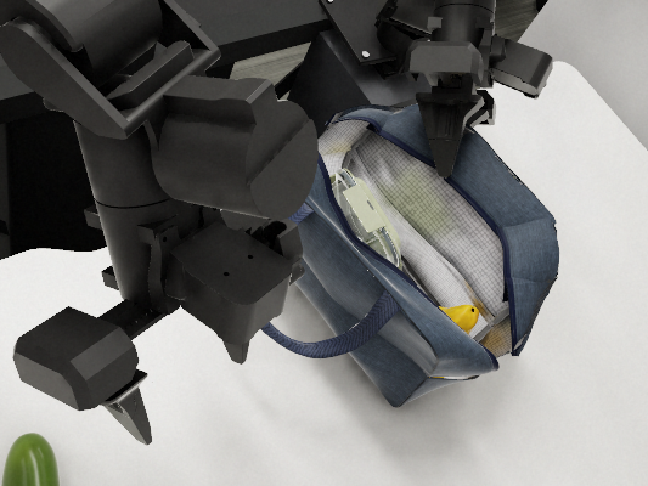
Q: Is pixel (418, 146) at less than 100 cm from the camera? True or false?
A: True.
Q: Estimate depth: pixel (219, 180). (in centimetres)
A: Roughly 34.5 cm.
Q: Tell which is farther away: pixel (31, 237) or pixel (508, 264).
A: Pixel (31, 237).
